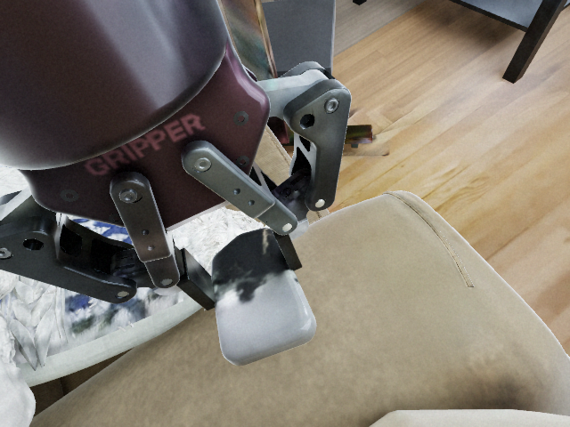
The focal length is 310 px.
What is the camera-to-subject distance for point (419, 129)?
3.892 feet

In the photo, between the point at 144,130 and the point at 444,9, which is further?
the point at 444,9

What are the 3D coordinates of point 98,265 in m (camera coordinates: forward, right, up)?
(0.142, -0.085, -0.024)

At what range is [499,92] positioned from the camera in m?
1.200

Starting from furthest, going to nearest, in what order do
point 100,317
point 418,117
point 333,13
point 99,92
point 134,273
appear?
point 333,13 > point 418,117 > point 100,317 > point 134,273 > point 99,92

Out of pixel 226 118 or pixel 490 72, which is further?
pixel 490 72

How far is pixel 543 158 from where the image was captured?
1041mm

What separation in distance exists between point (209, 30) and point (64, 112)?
38 millimetres

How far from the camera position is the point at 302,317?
154 mm

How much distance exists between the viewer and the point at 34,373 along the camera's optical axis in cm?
24.1

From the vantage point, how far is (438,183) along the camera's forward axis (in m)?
1.068

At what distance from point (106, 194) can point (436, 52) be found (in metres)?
1.605

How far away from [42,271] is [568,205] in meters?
1.279

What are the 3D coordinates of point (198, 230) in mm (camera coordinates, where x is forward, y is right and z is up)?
(320, -89, -18)

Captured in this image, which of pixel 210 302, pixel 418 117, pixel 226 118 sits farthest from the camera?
pixel 418 117

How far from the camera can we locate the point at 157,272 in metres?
0.137

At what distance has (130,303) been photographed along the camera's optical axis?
0.265 metres

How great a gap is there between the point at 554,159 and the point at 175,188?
52.04 inches

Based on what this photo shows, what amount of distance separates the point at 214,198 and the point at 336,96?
0.059 meters

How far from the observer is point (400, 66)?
1358 mm

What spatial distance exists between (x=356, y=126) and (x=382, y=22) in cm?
76.9

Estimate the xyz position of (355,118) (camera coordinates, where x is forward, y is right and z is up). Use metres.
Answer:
(1.266, 0.288, 0.386)

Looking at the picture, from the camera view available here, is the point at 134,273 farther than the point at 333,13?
No
